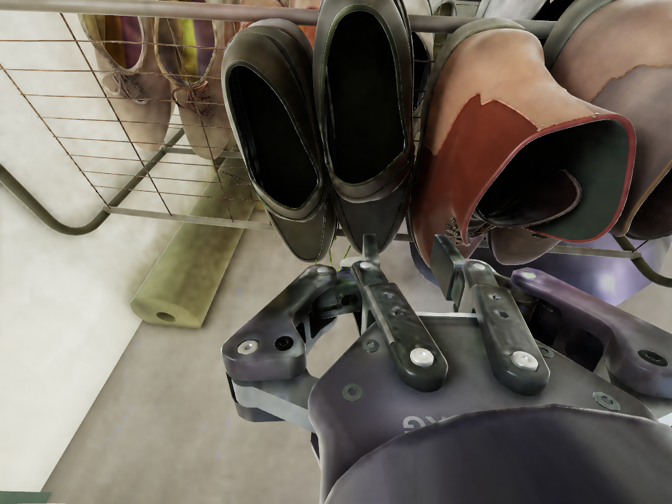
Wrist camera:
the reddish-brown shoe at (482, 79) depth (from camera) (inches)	7.8
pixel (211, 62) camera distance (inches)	15.4
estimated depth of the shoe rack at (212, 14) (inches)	10.4
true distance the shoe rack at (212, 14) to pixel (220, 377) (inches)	22.0
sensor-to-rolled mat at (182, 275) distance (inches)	23.0
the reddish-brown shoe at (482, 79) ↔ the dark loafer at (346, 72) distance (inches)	4.8
